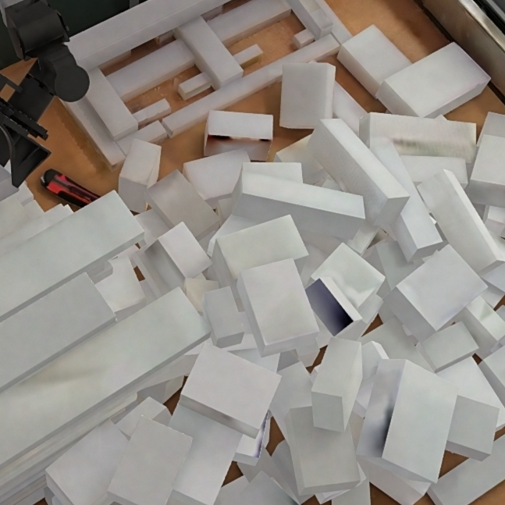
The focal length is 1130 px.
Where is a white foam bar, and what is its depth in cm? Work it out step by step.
Position in the image: (380, 209)
Edge pixels: (316, 126), (397, 217)
Apparent size = sqrt((397 - 316)**2 + (217 - 126)**2) = 122 px
Real size ~ 20.4 cm
Depth = focal length * real size / apparent size = 1130 * 20.4 / 122 = 189.0 cm
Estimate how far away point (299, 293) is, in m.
1.568
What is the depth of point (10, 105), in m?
1.728
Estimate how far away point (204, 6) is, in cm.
211.9
